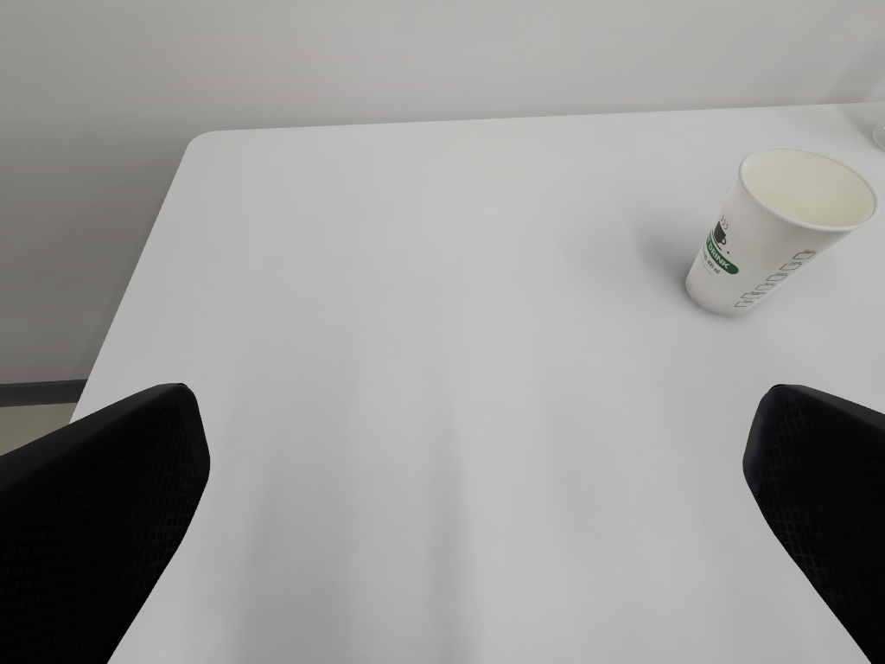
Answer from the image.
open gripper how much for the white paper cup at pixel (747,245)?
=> 8.2 centimetres
